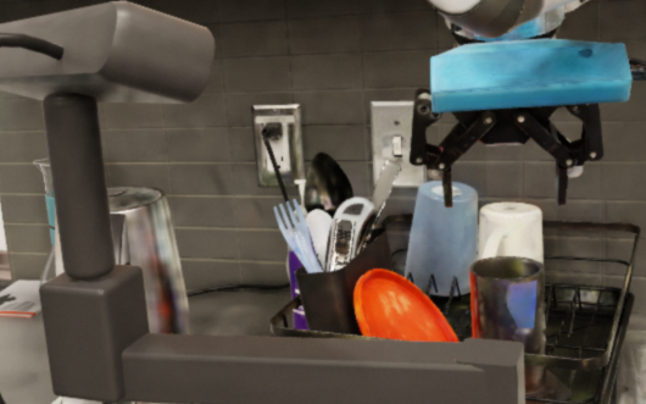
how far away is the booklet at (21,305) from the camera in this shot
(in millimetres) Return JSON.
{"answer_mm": 1317}
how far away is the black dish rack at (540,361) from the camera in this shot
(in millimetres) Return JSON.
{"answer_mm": 774}
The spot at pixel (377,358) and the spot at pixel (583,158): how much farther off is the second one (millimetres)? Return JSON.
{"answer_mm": 363}
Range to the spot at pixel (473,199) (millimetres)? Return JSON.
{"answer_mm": 1104}
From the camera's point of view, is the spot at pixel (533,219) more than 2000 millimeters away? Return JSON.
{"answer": false}
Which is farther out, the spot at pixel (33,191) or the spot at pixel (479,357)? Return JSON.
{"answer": "spot at pixel (33,191)"}
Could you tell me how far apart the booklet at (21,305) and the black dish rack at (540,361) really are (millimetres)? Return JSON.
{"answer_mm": 819}
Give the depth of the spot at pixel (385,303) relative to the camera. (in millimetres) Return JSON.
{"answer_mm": 940}
